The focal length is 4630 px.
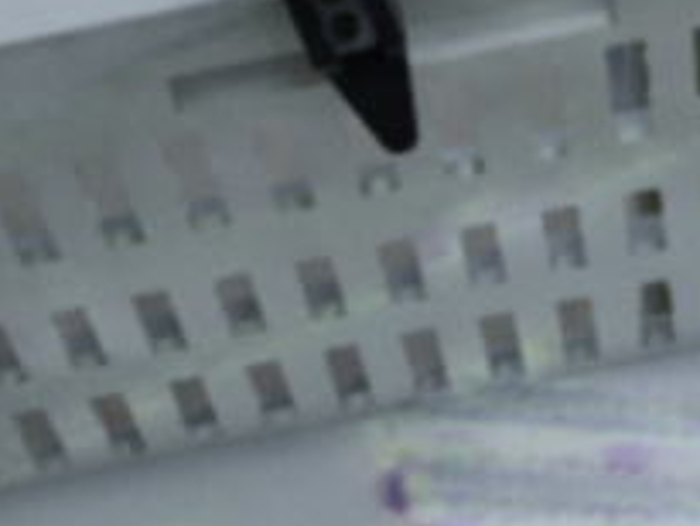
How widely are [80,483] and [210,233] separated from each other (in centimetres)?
16.3

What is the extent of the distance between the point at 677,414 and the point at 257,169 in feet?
0.681

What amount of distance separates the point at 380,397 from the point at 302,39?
0.271 meters

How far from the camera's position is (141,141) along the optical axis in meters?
1.039

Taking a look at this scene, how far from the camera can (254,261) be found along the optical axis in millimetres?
1119

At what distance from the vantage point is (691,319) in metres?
1.214

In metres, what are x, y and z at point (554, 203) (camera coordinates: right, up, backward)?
(0.050, 0.014, -1.119)

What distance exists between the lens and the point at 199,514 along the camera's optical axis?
1236mm

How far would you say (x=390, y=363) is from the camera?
120.4 cm

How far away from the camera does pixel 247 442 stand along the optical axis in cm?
124.0

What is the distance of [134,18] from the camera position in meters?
0.976

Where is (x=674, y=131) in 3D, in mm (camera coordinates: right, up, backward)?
(76, 31, -1091)

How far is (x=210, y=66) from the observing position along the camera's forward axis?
1008 millimetres

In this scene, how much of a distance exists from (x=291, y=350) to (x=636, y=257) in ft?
0.300

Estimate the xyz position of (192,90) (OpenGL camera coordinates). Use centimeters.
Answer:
(-3.5, 3.8, -102.9)

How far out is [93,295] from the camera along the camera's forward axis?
1121 millimetres

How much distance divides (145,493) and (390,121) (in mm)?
270
